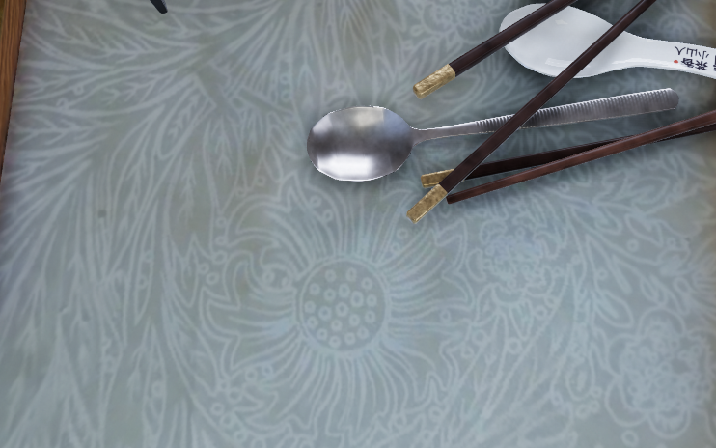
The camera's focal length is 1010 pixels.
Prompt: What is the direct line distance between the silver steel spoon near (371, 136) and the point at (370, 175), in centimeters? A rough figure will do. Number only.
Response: 2

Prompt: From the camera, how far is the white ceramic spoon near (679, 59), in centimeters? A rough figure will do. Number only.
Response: 52

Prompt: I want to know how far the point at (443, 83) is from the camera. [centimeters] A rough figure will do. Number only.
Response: 51

